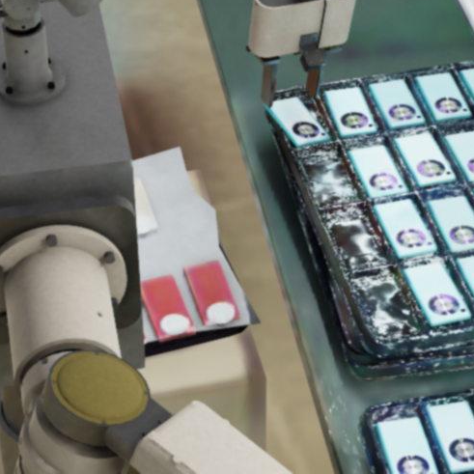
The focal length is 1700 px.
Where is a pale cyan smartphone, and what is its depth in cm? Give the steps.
Position in the image: (404, 458)
Opposite edges: (385, 455), (427, 441)
Size in the image = sqrt((427 - 385)**2 + (455 - 441)**2) = 44 px
True size ~ 5.6 cm
Distance = focal length * true size / size in the image = 1700 * 5.6 / 44 = 216.4 cm
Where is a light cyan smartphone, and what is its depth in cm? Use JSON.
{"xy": [300, 119], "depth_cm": 244.5}
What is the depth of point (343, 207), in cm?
230.2
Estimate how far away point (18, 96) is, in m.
1.59
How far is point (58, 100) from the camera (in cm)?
159.4
